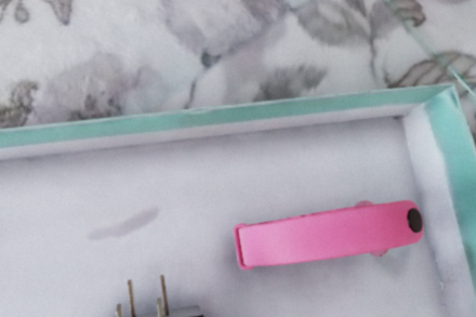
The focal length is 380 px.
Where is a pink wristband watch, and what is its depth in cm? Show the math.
Pixel: (302, 240)
Opposite edges: (234, 242), (422, 223)
Apparent size = √((422 - 234)² + (242 - 223)²) = 189 px
True size ≈ 6.9 cm
Distance = focal length · true size / apparent size = 380 · 6.9 / 189 = 13.9 cm
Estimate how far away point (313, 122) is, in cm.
18.1
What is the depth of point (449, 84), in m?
0.160
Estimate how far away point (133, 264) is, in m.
0.166
